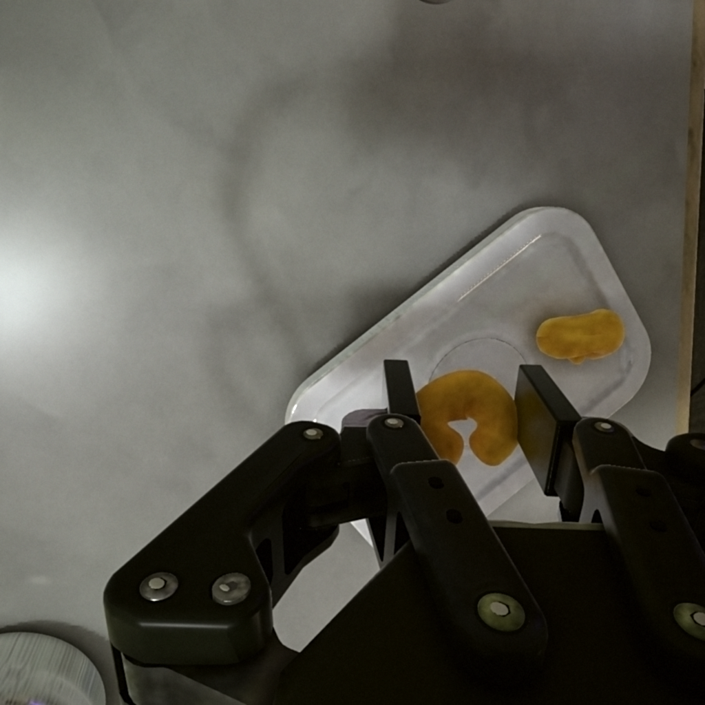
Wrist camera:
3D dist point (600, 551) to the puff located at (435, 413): 76 mm
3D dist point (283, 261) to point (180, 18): 99 mm
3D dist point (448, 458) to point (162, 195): 154 mm
